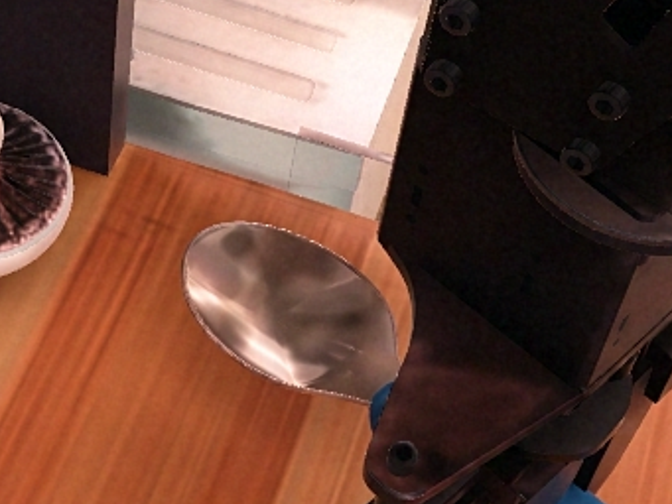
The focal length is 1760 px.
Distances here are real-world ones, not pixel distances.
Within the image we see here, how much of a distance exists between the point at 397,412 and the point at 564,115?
0.063m

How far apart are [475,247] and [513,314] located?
13mm

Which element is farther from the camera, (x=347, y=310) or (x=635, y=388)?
(x=347, y=310)

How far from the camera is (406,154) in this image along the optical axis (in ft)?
0.931

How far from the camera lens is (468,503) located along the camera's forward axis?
29.4 centimetres

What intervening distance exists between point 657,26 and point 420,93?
59 mm

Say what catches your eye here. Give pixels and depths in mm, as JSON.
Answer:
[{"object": "spoon", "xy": [322, 300], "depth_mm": 370}]

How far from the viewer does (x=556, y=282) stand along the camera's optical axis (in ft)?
0.898

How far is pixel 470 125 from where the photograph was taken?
10.57 inches

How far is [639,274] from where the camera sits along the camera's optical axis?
0.265 metres

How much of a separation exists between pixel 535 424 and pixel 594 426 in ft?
0.055

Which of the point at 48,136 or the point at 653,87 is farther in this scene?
the point at 48,136

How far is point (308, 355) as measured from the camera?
36.1 centimetres

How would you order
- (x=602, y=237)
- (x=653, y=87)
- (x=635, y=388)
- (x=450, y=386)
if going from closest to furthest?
(x=653, y=87)
(x=602, y=237)
(x=450, y=386)
(x=635, y=388)

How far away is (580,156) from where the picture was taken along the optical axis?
0.239 m

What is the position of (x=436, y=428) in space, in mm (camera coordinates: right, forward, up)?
(16, 278, -28)

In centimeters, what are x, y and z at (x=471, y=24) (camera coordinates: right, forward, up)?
(1.8, 23.5, 3.0)

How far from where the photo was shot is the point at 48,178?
39.6cm
